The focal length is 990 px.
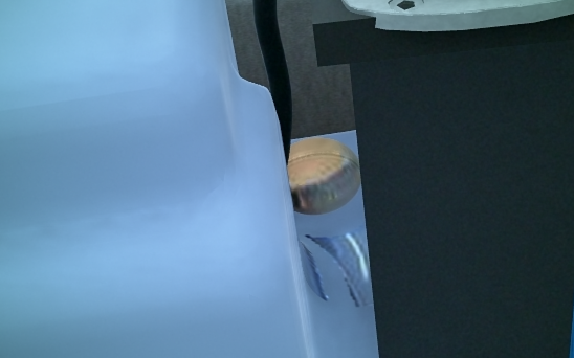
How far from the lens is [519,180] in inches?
24.55

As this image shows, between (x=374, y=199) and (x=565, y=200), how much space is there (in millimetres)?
122

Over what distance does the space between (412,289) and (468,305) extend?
1.74 inches

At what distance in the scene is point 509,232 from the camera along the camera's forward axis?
2.140ft

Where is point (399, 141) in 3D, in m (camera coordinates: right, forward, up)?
(0.069, 0.604, 0.023)

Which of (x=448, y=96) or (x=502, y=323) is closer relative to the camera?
(x=448, y=96)

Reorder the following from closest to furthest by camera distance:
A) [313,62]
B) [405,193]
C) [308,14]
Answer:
1. [405,193]
2. [313,62]
3. [308,14]

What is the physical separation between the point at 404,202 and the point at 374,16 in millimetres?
196

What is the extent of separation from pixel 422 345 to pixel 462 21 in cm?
33.3

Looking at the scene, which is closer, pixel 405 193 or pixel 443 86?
pixel 443 86

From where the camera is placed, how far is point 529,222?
0.646 metres

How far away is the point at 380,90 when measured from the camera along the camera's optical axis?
0.579 m

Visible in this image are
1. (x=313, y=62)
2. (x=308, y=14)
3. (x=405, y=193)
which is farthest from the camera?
(x=308, y=14)

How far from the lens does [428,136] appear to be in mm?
601

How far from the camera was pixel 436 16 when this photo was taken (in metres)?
0.455

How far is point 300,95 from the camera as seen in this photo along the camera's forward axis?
5.529ft

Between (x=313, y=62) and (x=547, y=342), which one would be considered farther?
(x=313, y=62)

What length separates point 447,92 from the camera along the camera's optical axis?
580 mm

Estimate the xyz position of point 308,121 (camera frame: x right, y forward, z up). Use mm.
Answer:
(35, 1625, 94)

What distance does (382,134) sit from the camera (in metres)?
0.600

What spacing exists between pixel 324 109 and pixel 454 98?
1066 mm

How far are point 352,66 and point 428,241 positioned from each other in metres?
0.149

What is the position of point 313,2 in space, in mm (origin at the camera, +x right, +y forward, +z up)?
(13, 483, 86)
